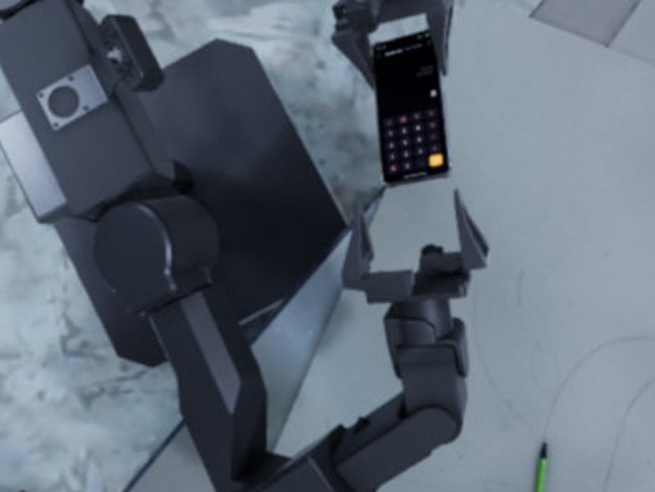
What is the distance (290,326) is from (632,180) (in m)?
0.56

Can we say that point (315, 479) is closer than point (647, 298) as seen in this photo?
Yes

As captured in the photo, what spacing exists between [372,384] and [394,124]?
48.4cm

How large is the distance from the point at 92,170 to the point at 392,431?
0.47 m

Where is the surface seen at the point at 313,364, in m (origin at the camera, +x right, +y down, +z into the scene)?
(-0.022, 0.182, 1.096)

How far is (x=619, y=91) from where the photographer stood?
1.06 m

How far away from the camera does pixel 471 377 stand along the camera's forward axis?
1069 mm

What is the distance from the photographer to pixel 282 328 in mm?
1113

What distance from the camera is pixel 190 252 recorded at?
2.845ft

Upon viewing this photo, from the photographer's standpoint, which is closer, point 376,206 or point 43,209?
point 43,209

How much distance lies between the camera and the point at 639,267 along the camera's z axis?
3.435 ft

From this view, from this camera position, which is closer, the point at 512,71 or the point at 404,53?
the point at 404,53

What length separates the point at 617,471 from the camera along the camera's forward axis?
1042 mm

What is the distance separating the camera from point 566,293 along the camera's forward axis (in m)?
1.06

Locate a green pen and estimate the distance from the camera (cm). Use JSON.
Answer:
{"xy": [543, 456], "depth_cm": 104.5}

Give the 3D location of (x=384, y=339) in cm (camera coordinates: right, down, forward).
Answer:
(8.7, 14.3, 108.5)

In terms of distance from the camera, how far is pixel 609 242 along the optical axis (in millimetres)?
1053

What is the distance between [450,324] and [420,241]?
36.1 centimetres
